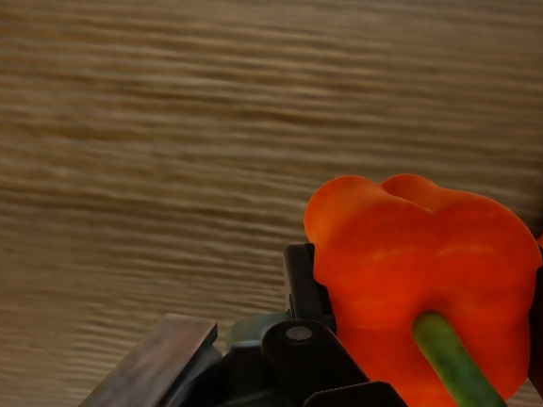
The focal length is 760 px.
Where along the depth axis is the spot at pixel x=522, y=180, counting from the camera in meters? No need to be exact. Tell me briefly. Approximately 0.27 m.
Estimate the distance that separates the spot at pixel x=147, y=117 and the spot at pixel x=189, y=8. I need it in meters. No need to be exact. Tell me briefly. roughly 0.04 m
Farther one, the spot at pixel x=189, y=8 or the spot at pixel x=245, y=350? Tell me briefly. The spot at pixel x=189, y=8 is further away.
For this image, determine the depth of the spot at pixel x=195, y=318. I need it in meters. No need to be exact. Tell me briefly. Roughly 0.12 m from the viewpoint.
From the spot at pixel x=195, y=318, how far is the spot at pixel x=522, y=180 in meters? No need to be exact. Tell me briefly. Estimated: 0.18 m.
